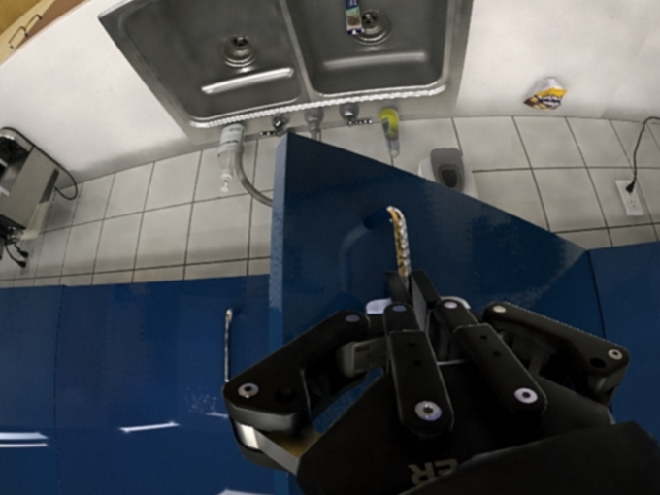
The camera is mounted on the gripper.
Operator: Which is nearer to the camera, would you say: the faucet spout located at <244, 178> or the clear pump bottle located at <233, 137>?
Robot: The faucet spout.
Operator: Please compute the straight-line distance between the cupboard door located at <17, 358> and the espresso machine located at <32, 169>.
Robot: 29.5 in.
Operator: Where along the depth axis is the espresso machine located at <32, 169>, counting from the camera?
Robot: 35.1 in.
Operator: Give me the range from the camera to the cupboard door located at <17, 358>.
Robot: 20.0 in.
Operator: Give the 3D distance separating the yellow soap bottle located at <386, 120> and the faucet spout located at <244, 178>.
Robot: 17.0 in.
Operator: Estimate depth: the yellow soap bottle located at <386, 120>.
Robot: 35.7 in.
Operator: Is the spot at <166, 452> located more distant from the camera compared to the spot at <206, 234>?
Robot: No.
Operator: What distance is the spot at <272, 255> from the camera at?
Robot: 7.1 in.
